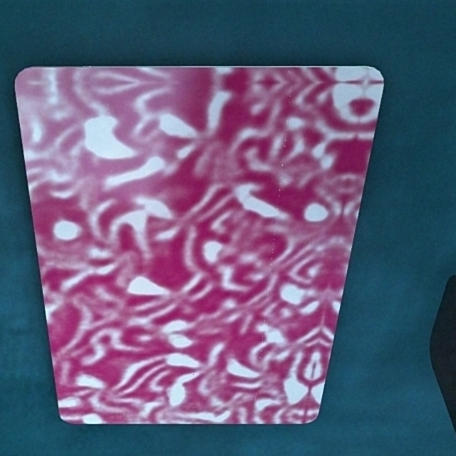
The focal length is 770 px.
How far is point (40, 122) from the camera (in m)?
0.12
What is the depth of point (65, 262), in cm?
14.1
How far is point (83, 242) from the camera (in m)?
0.14
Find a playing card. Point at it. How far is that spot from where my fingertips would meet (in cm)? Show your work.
Where the fingertips would meet: at (203, 287), depth ≈ 14.4 cm
Playing card: at (202, 311), depth ≈ 14.9 cm
Forward = object depth − fingertip depth = 14.9 − 14.4 = 0.5 cm
Right of the fingertips ≈ 0.0 cm
Down from the fingertips ≈ 0.5 cm
Total distance = √(forward² + right² + down²) = √(0.5² + 0.0² + 0.5²) = 0.7 cm
